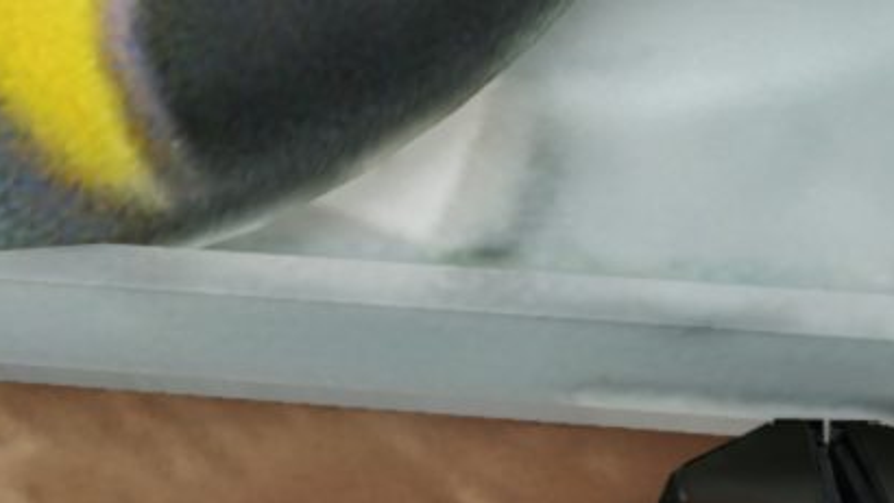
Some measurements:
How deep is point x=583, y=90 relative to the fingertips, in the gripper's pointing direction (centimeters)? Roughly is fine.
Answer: 2 cm
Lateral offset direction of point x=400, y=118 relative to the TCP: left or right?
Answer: left
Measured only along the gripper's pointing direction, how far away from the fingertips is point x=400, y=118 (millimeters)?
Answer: 8 mm
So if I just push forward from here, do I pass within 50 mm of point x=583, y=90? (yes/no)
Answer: yes
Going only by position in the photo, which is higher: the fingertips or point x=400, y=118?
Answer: point x=400, y=118
